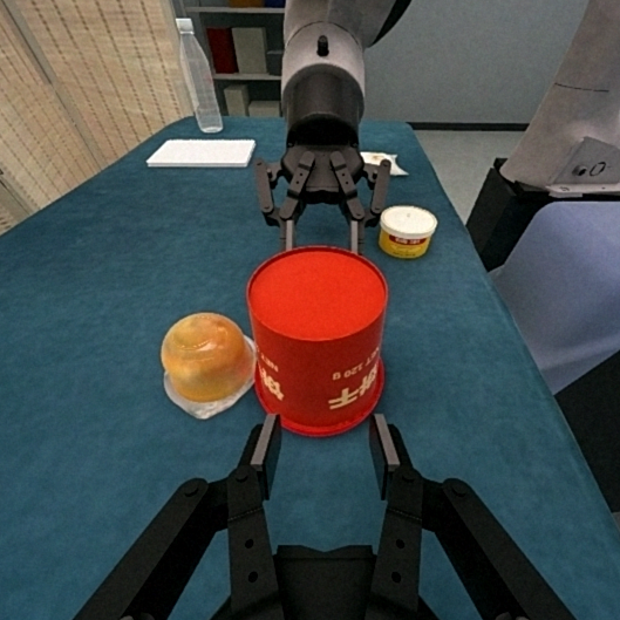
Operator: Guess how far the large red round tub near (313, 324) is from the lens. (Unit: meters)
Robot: 0.158
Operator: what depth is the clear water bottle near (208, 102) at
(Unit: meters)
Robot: 0.766
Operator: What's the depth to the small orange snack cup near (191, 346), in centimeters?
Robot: 21.8
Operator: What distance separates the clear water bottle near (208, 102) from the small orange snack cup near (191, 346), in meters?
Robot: 0.798
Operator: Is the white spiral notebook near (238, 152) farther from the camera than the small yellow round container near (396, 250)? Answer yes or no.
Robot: Yes
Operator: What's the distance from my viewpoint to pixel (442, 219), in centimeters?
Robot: 45.2
